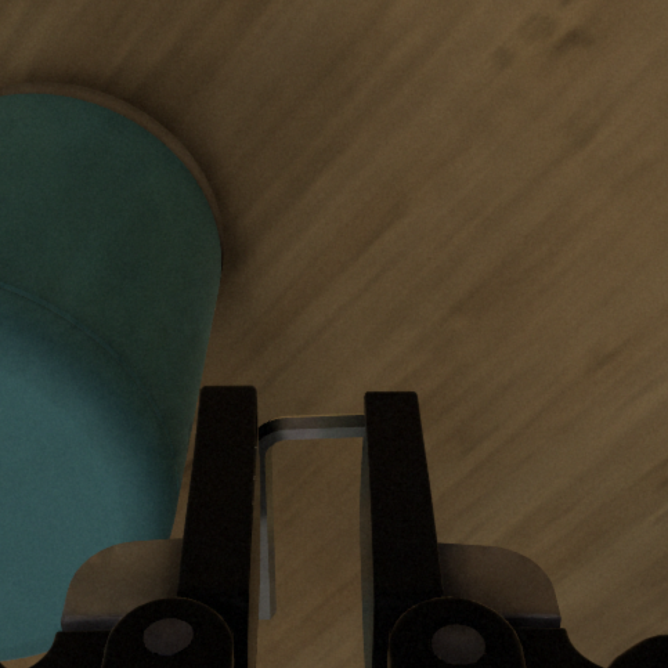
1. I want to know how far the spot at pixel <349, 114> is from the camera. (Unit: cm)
27.2 centimeters.
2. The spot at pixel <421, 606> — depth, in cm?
10.2 centimeters.
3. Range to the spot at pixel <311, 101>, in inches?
10.7 inches.
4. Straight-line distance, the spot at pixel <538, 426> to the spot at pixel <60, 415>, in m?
0.180 meters.
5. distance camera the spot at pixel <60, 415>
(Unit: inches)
7.1 inches.
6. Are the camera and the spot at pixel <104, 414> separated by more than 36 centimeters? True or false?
False.
